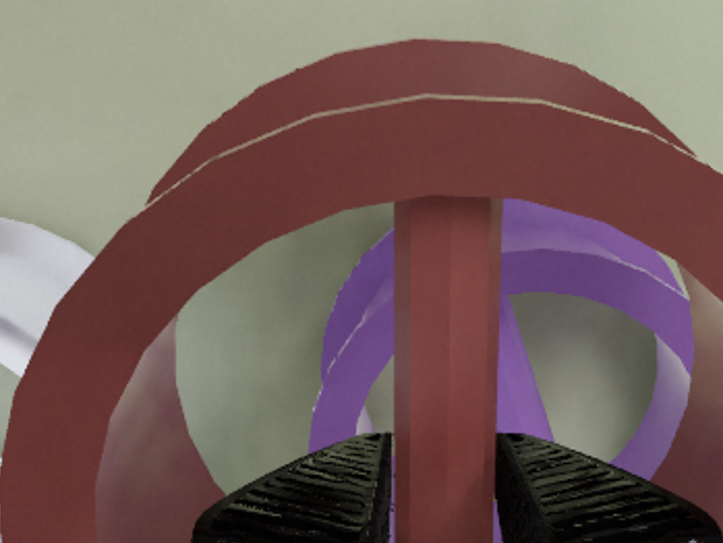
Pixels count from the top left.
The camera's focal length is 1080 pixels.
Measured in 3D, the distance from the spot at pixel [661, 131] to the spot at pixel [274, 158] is 4.0 inches.
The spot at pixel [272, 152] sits 6.1 inches from the camera.
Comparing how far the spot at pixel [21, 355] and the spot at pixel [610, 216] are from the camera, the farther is the spot at pixel [21, 355].
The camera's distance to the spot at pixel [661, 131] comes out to 8.8 inches.
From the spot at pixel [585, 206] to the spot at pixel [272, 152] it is 1.8 inches.
